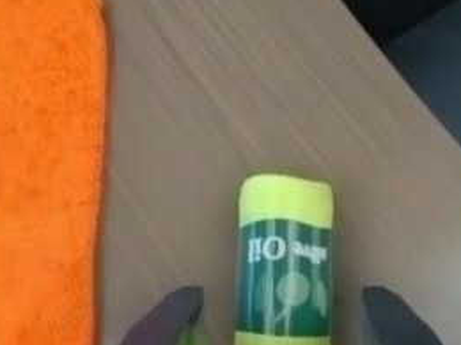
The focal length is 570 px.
The fingertips would draw level with the spot at pixel 376,269 after a forward move of 1.0 in.
The lateral shift required before the jaws line up with the spot at pixel 376,269 is 1.4 in right.
